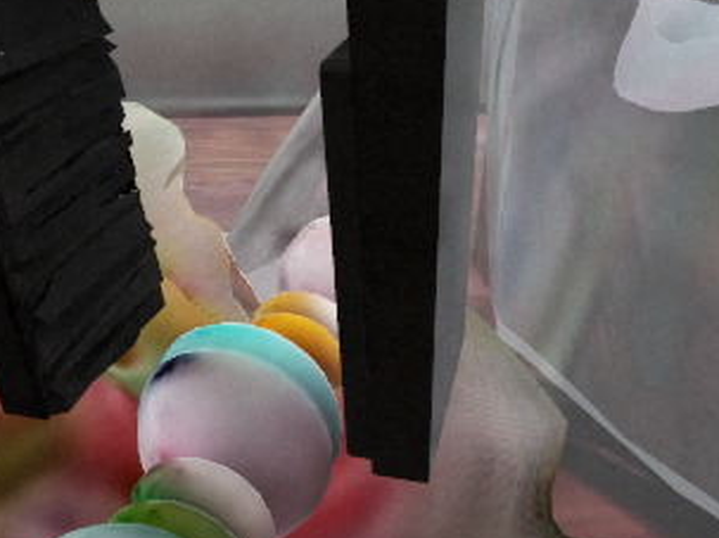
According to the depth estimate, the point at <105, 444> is 4.1 in from the camera.
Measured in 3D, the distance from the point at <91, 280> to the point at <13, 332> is 0.5 in.
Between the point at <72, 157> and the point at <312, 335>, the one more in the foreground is the point at <72, 157>.
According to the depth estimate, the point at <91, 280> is 3.9 in from the camera.
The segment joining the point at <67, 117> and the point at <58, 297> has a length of 0.9 in.
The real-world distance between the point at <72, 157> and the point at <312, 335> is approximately 1.7 in.
